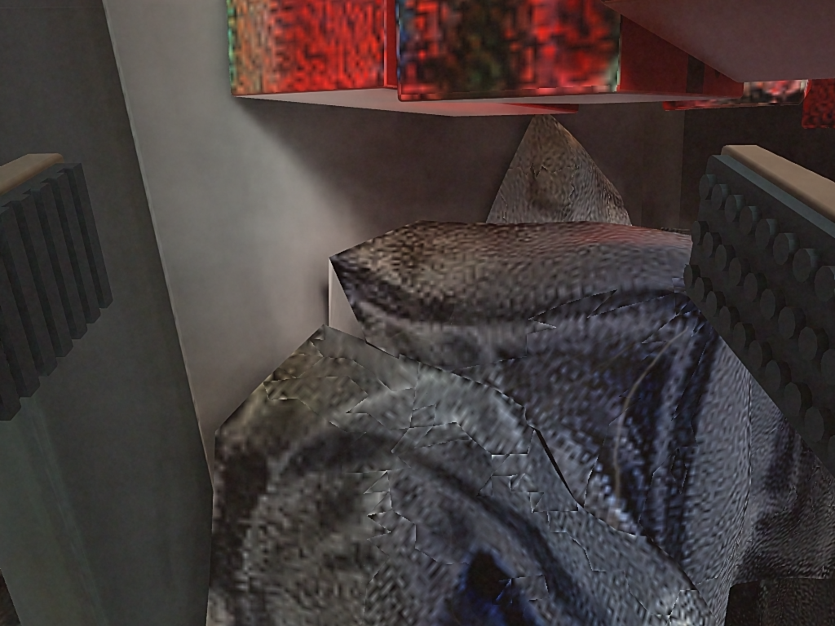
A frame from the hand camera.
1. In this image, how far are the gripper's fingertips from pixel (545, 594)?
Close to 0.121 metres.
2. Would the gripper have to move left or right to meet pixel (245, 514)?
Hmm, left.
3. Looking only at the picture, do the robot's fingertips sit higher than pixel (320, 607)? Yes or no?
Yes.
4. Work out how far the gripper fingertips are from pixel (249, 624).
It measures 0.146 metres.
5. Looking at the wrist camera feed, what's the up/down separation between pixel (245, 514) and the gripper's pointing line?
Should be 0.104 metres down.
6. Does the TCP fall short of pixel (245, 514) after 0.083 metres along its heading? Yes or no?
no
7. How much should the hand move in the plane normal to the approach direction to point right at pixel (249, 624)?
Move 0.044 metres left and 0.135 metres down.
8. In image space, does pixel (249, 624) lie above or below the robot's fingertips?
Pixel (249, 624) appears below the robot's fingertips in the image.
